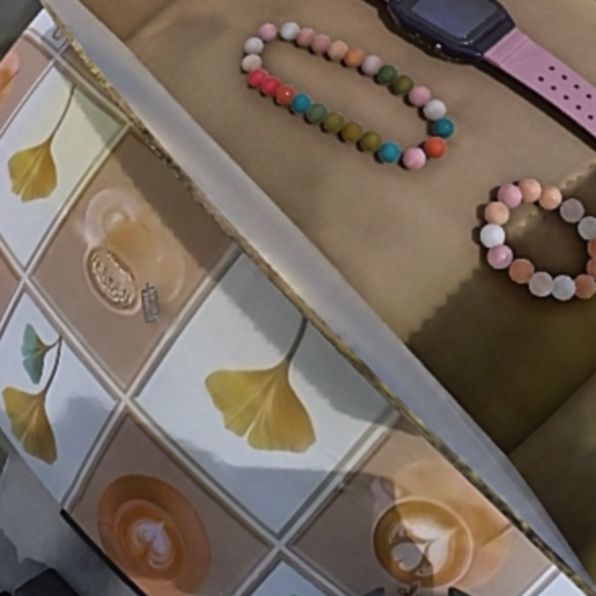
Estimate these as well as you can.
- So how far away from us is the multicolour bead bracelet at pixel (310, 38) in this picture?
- 20.3 centimetres.
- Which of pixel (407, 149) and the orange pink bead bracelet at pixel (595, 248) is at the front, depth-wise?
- The orange pink bead bracelet at pixel (595, 248).
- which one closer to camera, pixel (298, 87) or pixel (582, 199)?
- Pixel (582, 199).
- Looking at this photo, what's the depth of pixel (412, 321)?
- 18.3 centimetres.
